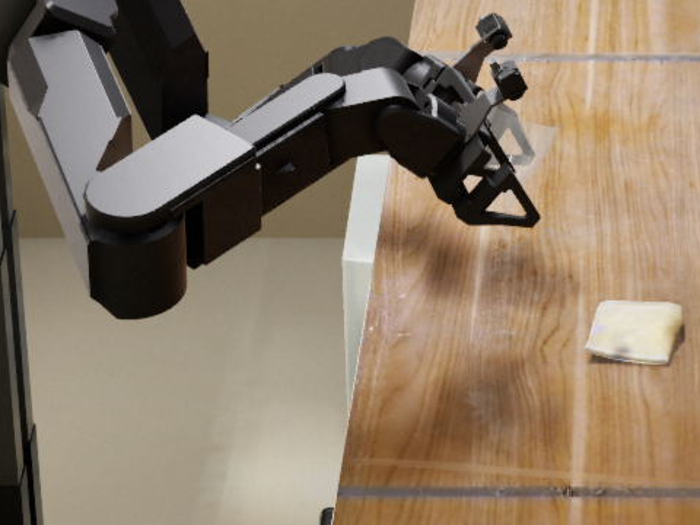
Input: What depth would a depth sensor at the camera report for the point at (92, 279)? Tell me briefly.
Output: Somewhere near 3.11 metres.
Input: The yellow cloth located at (654, 323) or the point at (261, 503), farther from camera? Answer in a sentence.
Output: The more distant is the point at (261, 503).
Input: Hey, which is nearer the camera, the point at (611, 70) or the point at (578, 308)? Tell me briefly.
Output: The point at (578, 308), by the look of it.
Input: Check whether the distance from the camera to the point at (607, 309) is below 5 metres. Write 1 for yes and 0 for no.
Output: 1
Input: Distance from the yellow cloth located at (654, 323) to the point at (19, 490)? Answer in a sentence.
Output: I get 0.76 metres.
Input: What's the depth to the point at (522, 353)? Tell me briefly.
Output: Depth: 3.44 metres.
